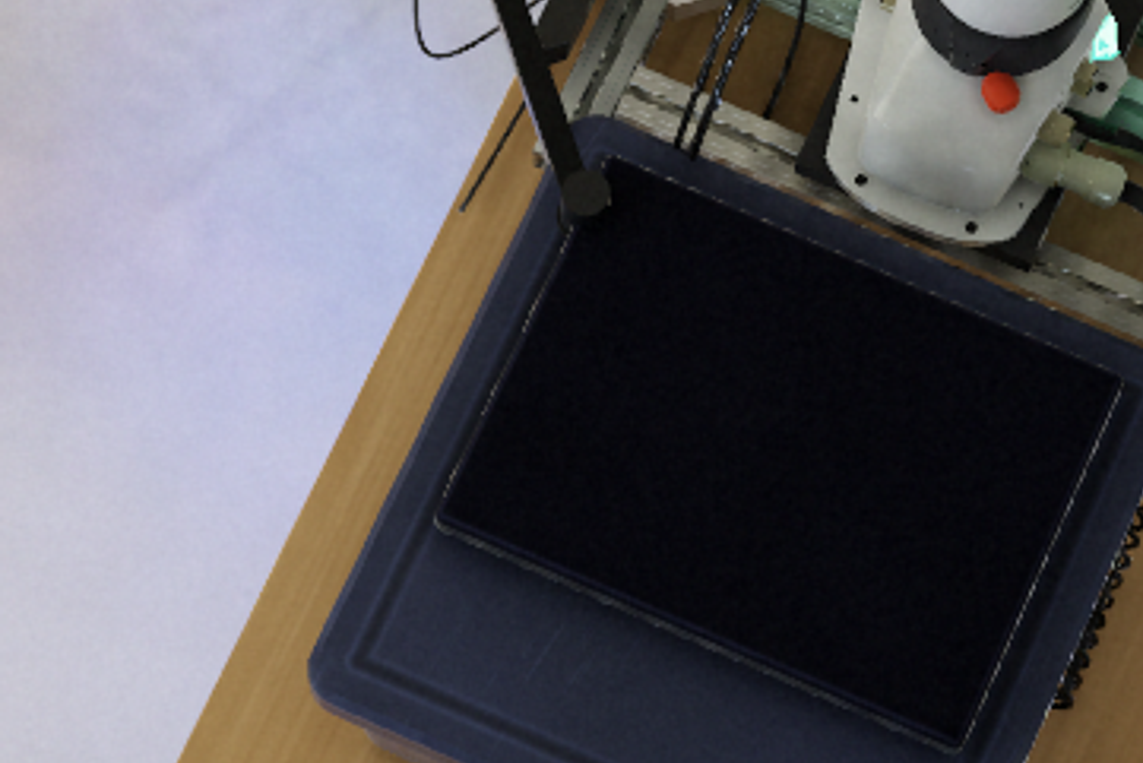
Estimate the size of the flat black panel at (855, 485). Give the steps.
Physical size ≈ 35.9 cm
Endpoints: (519, 337), (1041, 567)
Size in the image = √((1041 − 519)² + (567 − 337)²) = 570 px
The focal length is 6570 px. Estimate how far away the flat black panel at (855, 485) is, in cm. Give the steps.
Depth = focal length × physical size ÷ size in the image = 6570 × 35.9 ÷ 570 = 413.8 cm
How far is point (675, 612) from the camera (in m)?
4.077
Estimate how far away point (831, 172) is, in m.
4.356
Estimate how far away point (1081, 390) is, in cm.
414.6
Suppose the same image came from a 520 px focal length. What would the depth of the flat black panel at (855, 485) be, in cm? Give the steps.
Depth = focal length × physical size ÷ size in the image = 520 × 35.9 ÷ 570 = 32.8 cm
